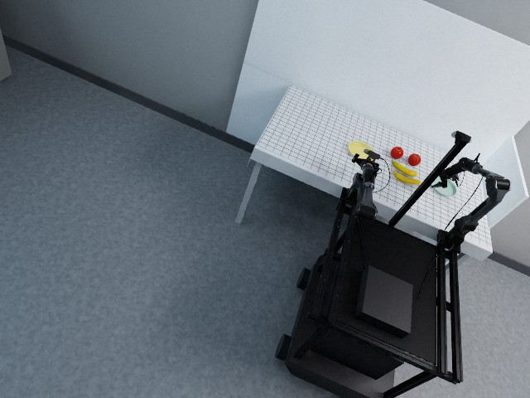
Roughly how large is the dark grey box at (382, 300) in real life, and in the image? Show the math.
Actual size ~ 24.4 cm
Opposite edges: (359, 290), (411, 313)
Size in the image = sqrt((411 - 359)**2 + (313 - 290)**2) = 57 px
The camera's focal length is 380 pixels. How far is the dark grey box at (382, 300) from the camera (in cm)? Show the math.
Distance = focal length * actual size / size in the image = 380 * 24.4 / 57 = 162.7 cm
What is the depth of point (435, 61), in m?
2.35
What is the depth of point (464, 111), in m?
2.50
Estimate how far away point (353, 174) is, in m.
2.28
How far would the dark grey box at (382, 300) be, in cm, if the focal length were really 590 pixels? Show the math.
Distance = focal length * actual size / size in the image = 590 * 24.4 / 57 = 252.6 cm
